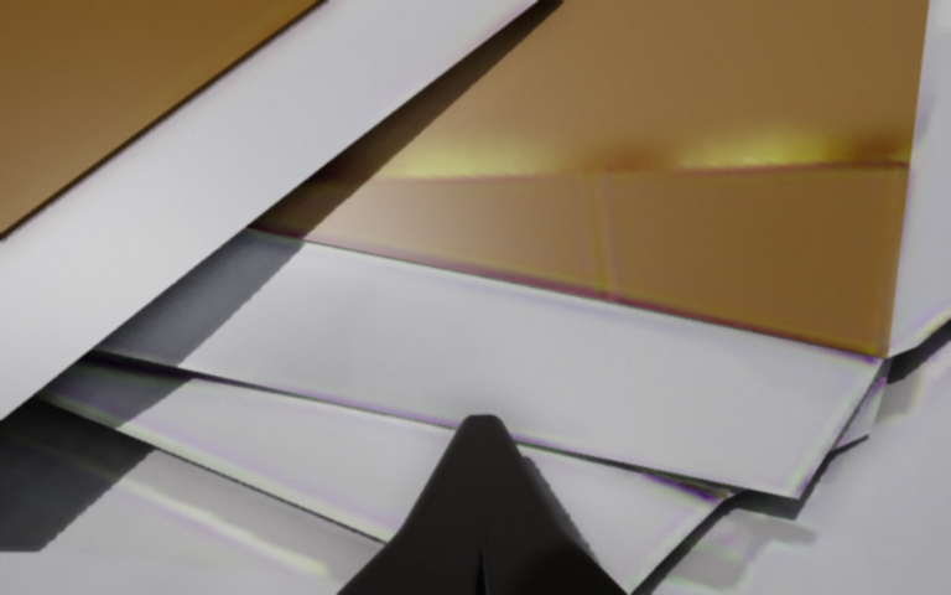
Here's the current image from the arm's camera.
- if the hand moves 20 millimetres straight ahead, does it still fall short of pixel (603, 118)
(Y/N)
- Y
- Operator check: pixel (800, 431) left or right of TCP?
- right
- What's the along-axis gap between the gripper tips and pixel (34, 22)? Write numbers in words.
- thirty-seven millimetres
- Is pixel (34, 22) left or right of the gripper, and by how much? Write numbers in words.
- left by sixty-three millimetres
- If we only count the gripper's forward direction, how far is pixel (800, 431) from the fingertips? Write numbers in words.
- eight millimetres
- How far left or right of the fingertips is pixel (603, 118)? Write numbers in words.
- right by eighteen millimetres
